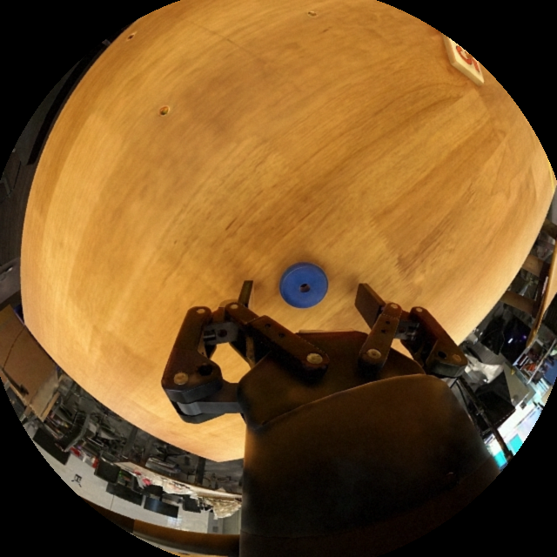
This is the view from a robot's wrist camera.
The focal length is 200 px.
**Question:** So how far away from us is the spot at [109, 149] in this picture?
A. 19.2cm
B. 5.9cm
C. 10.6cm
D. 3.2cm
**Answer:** C.

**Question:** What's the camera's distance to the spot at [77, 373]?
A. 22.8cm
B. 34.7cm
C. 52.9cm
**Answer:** A.

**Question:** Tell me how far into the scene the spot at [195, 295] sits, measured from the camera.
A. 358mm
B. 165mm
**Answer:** B.

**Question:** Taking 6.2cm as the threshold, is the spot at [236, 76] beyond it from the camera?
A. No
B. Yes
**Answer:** B.

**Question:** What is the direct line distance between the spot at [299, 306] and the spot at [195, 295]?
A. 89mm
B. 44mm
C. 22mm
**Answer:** A.

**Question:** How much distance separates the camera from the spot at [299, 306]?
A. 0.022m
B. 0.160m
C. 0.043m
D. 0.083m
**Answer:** B.

